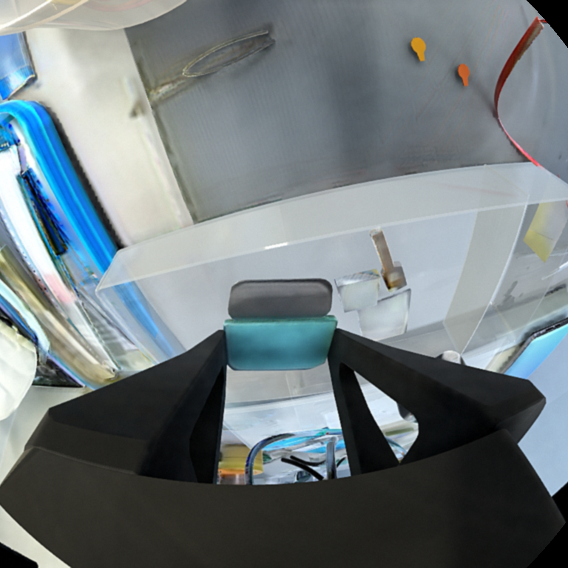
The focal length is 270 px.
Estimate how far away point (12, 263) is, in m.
0.10
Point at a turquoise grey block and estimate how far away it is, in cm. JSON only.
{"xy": [275, 313], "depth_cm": 9.6}
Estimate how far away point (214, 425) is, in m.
0.08
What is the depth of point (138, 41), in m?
0.06
